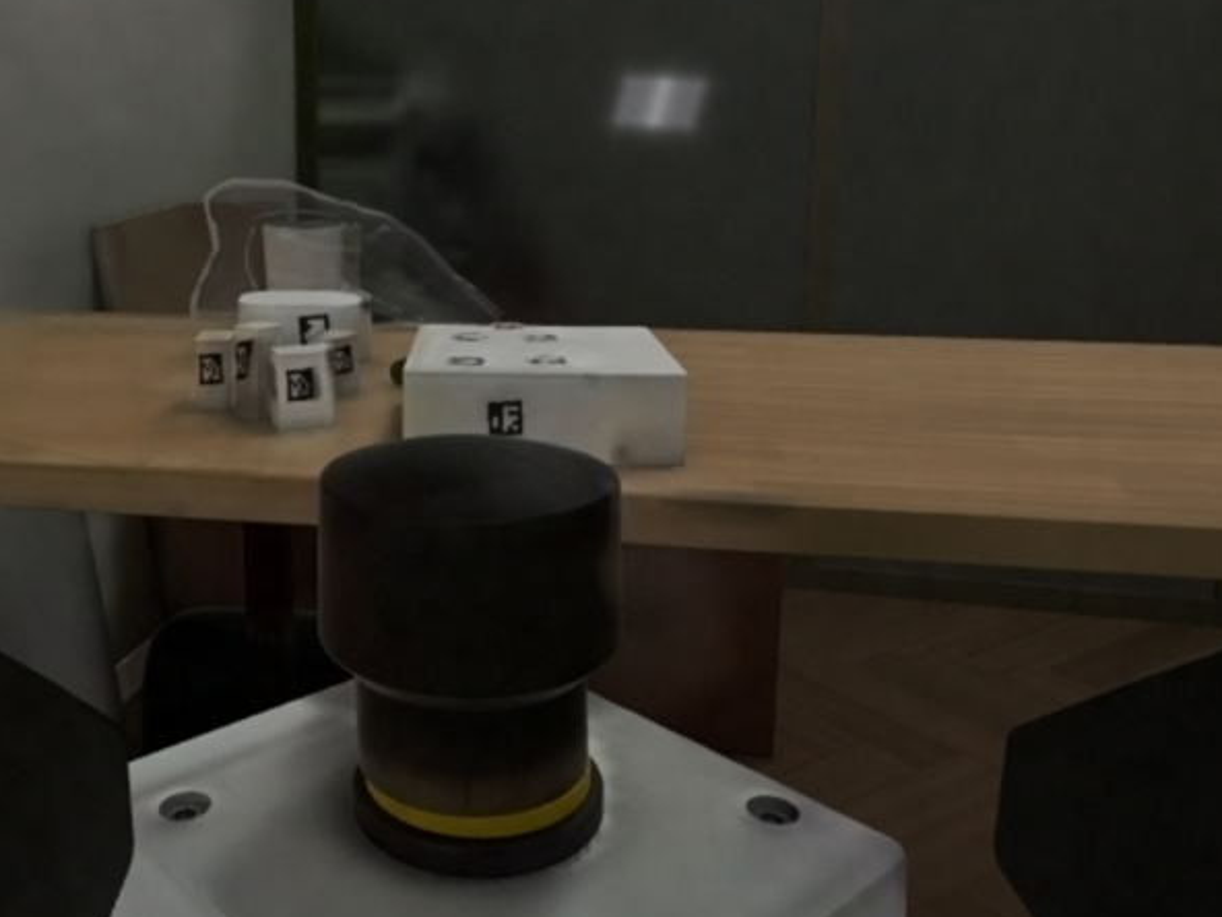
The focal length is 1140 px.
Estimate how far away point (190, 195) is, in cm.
191.9
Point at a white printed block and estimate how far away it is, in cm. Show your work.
Location: (314, 366)
Endpoints: (301, 345), (305, 427)
Size in pixels = √((305 - 301)² + (427 - 345)²) = 82 px
True size ≈ 5.3 cm
Distance from the camera = focal length · true size / size in pixels = 1140 · 5.3 / 82 = 73.7 cm
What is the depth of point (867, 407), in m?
0.802
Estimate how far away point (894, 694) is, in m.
1.817
